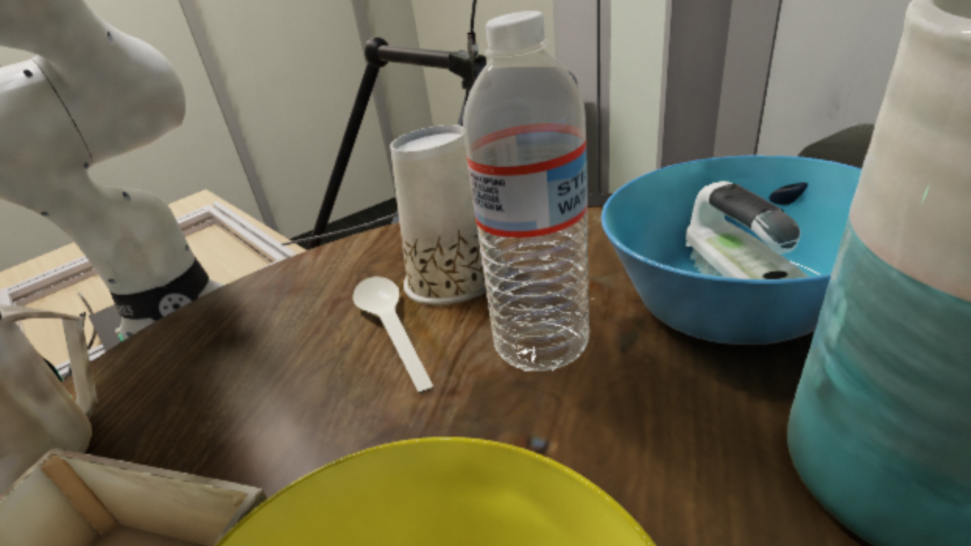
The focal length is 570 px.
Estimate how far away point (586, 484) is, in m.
0.21
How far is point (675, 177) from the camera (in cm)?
42.0
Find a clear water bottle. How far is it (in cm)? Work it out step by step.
Position in the image: (544, 211)
Opposite edges: (522, 48), (531, 371)
Span in pixels = √((531 - 522)² + (371 - 48)²) = 323 px
True span ≈ 17.8 cm
Depth = focal length · true span / span in pixels = 570 · 17.8 / 323 = 31.4 cm
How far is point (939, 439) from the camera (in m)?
0.19
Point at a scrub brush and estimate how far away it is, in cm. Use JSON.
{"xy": [719, 236], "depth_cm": 39.2}
